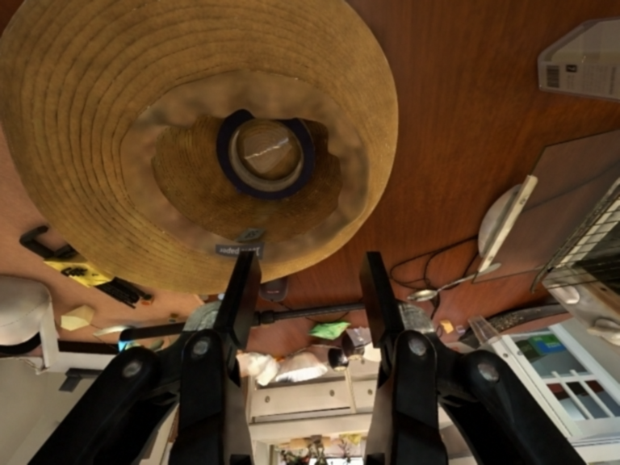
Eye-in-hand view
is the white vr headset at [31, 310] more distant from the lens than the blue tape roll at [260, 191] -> Yes.
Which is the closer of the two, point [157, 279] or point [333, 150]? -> Point [333, 150].
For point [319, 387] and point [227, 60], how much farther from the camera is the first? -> 132.3 centimeters.
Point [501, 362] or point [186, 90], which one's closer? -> Point [501, 362].
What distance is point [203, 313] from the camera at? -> 7.9 centimeters.
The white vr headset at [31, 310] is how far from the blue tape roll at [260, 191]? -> 45.9 centimeters.
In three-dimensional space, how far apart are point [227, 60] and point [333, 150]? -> 9.1 centimeters.
